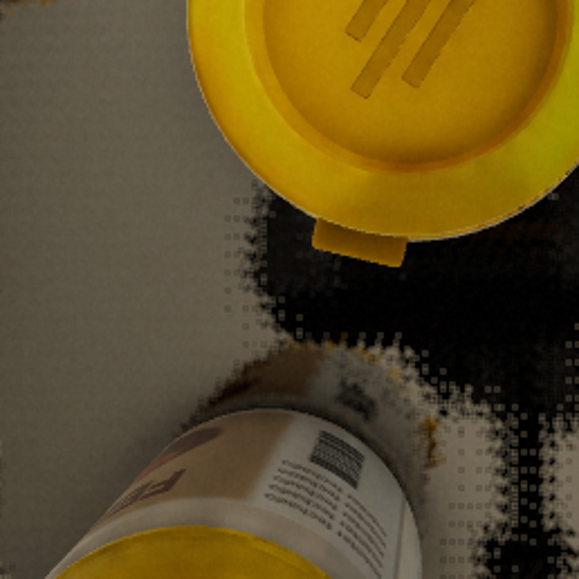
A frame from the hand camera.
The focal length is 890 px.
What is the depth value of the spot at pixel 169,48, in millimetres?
167 mm.
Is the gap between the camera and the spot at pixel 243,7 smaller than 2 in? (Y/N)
N.
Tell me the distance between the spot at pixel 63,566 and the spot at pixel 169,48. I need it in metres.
0.090 m.
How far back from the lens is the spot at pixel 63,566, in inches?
5.1 in.
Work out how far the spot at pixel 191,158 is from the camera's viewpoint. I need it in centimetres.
16.9 cm.
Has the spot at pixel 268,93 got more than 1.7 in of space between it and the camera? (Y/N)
Y.
